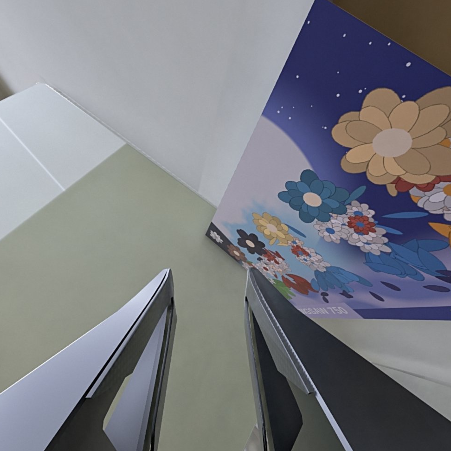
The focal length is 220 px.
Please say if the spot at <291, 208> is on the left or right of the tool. In the photo, the spot at <291, 208> is found to the right of the gripper.
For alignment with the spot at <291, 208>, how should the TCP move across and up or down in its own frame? The alignment correction needed for the spot at <291, 208> in the end effector's frame is 88 millimetres right and 34 millimetres down.
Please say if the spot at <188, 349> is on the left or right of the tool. In the photo, the spot at <188, 349> is found to the left of the gripper.
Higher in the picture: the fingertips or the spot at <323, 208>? The spot at <323, 208> is higher in the picture.
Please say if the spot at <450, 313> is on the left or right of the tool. In the photo, the spot at <450, 313> is found to the right of the gripper.
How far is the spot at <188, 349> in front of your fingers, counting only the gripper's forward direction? Projected onto the approach axis, the distance from the fingertips to the spot at <188, 349> comes to 148 millimetres.
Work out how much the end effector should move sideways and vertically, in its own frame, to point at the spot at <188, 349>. In the tool frame, pointing the fingers straight at the spot at <188, 349> calls for a shift of 42 millimetres left and 304 millimetres down.
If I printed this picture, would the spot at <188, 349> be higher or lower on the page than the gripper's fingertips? The spot at <188, 349> is lower in the picture.
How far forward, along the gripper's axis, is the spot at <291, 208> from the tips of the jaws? Depth-wise, along the approach, the spot at <291, 208> lies in front of the fingers by 141 millimetres.
